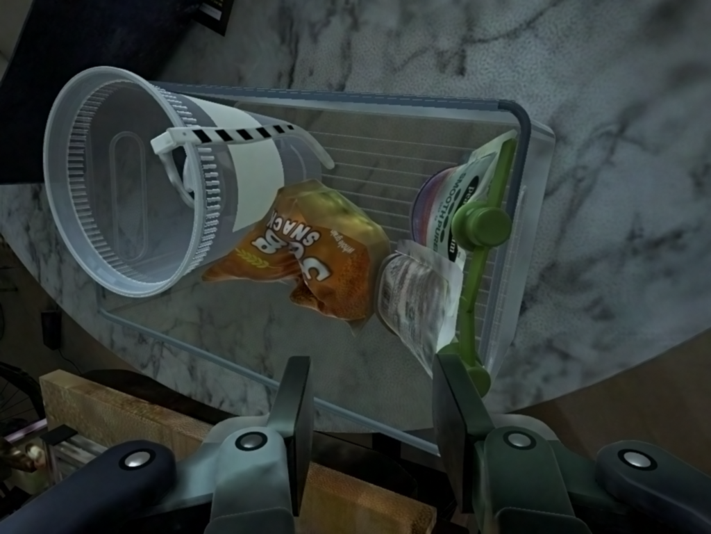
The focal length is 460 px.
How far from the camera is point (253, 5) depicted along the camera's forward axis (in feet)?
1.122

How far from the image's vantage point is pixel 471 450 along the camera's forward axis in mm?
92

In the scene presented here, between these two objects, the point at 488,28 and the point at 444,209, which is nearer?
the point at 444,209

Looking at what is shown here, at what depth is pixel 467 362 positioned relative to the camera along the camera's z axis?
6.75 inches

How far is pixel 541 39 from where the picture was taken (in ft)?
0.850

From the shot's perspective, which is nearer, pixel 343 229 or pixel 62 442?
pixel 343 229

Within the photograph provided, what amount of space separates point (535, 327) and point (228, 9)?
0.325m

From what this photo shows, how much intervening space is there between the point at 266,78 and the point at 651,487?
351 mm

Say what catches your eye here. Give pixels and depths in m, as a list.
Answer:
- orange snack bag (329,265): 0.266 m
- pouch (430,284): 0.219 m

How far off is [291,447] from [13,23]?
56.9 centimetres

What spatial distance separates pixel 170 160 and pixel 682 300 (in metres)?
0.281

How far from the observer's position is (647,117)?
0.244 meters

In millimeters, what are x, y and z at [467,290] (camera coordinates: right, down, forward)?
(41, 9, 168)

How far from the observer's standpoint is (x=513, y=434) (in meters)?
0.084

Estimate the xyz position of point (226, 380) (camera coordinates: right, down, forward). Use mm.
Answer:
(-126, 111, 447)

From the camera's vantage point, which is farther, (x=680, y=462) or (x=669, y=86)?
(x=669, y=86)

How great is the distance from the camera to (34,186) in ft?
1.744

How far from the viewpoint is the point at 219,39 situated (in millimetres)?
364
